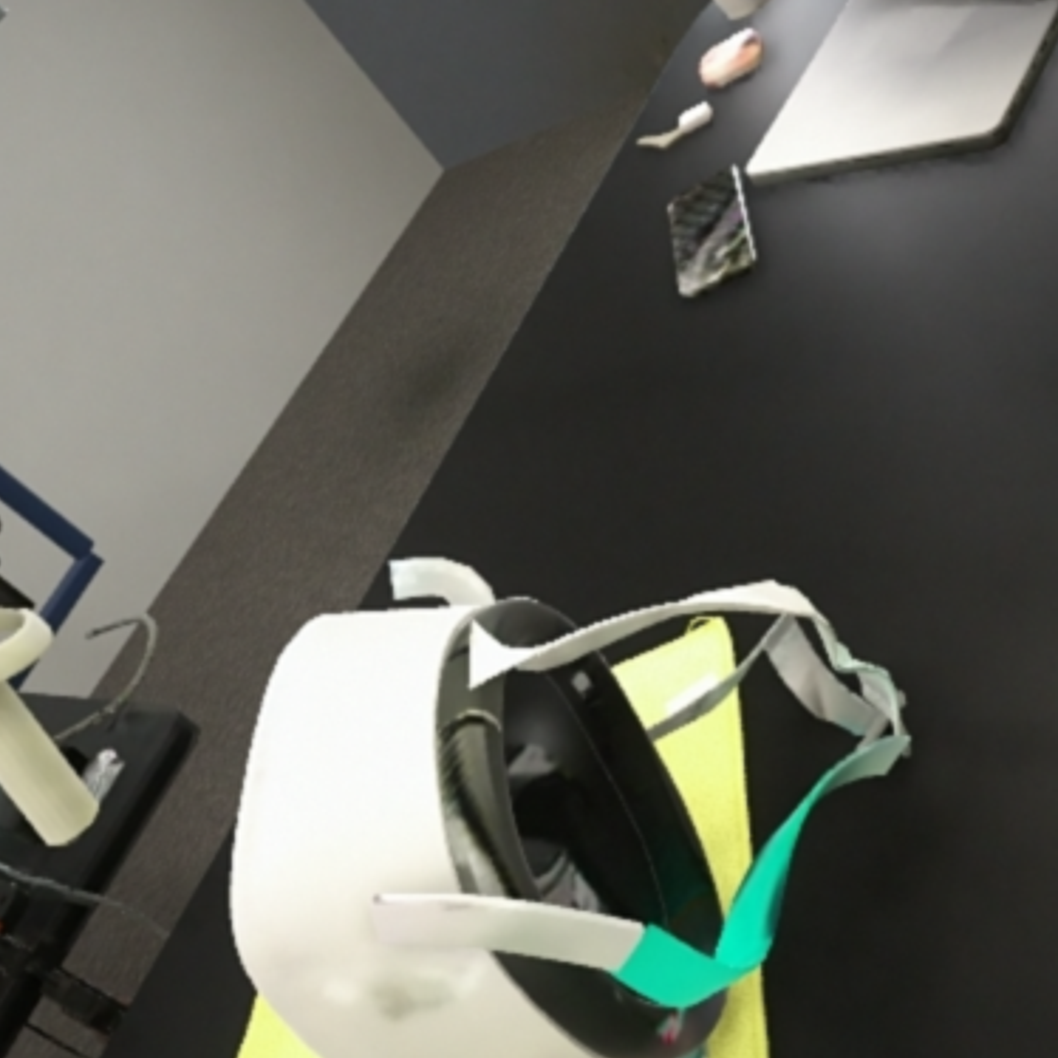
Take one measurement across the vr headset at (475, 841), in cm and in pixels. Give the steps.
Actual span ≈ 20.2 cm
Endpoints: (238, 825), (789, 863)
Span in the image = √((789 - 238)² + (863 - 825)²) = 552 px
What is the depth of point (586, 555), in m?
0.779
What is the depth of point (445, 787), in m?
0.421
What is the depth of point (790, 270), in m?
0.856
